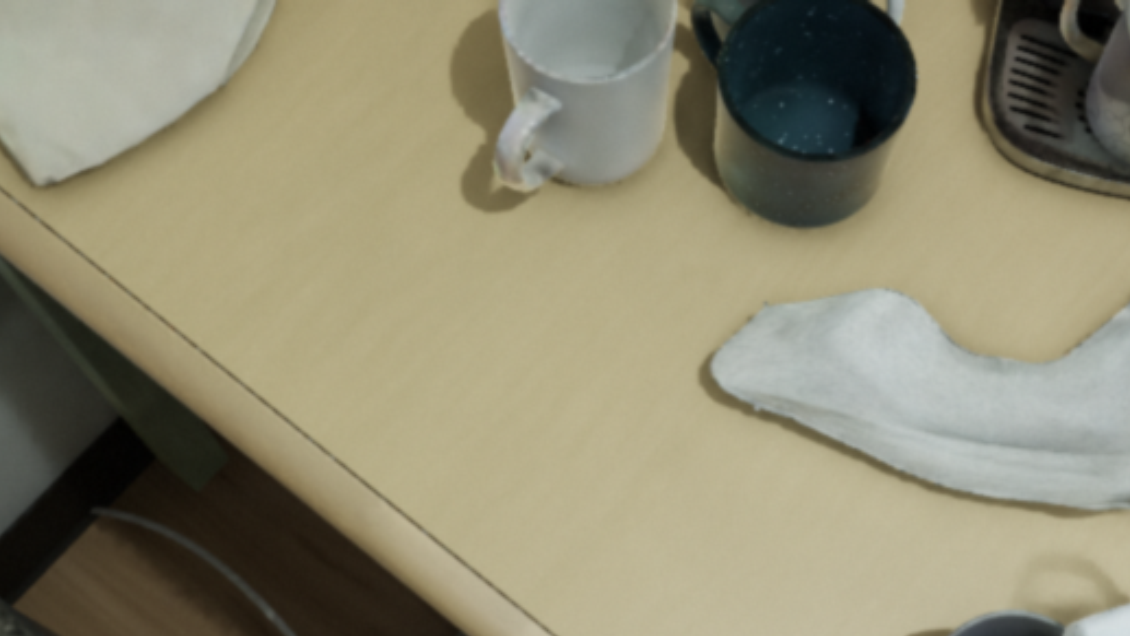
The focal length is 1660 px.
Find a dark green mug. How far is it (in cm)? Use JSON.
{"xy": [794, 90], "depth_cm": 96.5}
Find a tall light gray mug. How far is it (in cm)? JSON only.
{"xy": [575, 86], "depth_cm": 82.6}
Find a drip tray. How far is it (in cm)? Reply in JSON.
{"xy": [1076, 79], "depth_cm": 96.3}
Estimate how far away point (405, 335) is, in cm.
91.0
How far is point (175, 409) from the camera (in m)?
1.510
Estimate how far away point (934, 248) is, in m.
0.947
